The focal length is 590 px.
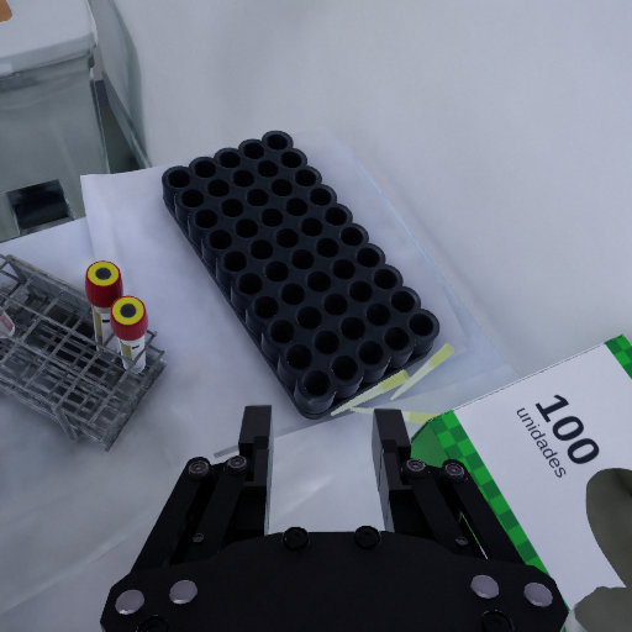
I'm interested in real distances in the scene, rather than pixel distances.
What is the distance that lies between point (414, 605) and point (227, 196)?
0.971 feet

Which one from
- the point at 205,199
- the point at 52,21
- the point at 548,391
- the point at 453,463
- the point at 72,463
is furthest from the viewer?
the point at 52,21

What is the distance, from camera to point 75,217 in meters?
1.290

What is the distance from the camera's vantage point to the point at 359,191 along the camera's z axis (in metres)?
0.417

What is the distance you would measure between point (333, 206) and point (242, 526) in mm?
267

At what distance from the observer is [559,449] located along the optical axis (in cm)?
26.2

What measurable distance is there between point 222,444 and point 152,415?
0.042 metres

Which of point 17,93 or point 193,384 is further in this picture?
point 17,93

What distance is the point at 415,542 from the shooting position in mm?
129

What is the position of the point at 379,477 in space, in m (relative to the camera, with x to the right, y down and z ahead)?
(0.018, 0.046, 0.170)

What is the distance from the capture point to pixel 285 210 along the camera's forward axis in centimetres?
37.0

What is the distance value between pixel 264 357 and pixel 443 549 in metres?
0.225

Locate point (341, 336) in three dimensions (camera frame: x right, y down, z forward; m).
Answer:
(0.014, 0.011, 0.331)

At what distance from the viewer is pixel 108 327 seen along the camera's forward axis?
29.3cm

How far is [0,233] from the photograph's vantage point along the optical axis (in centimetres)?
122.9

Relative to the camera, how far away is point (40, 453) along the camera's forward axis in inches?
11.97

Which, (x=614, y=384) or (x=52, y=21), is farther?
(x=52, y=21)
